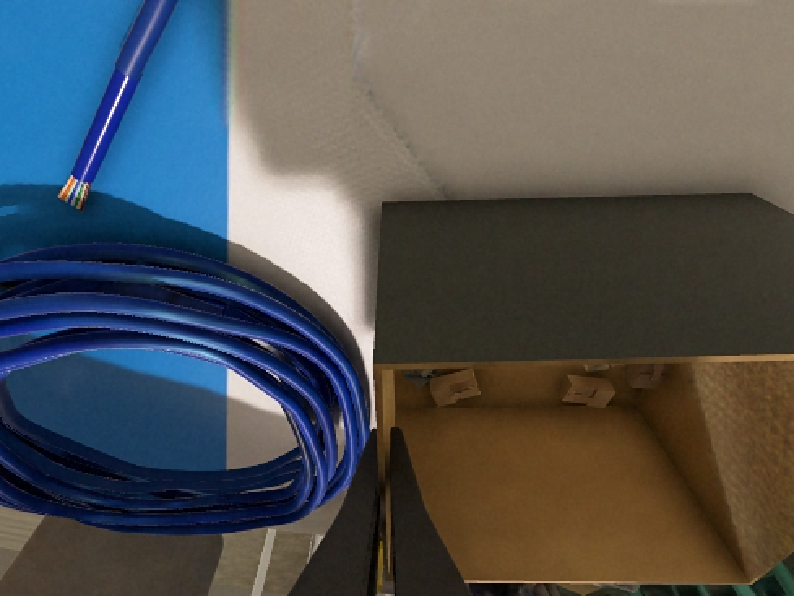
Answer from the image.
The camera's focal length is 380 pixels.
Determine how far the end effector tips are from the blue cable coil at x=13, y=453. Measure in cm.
20.0 cm
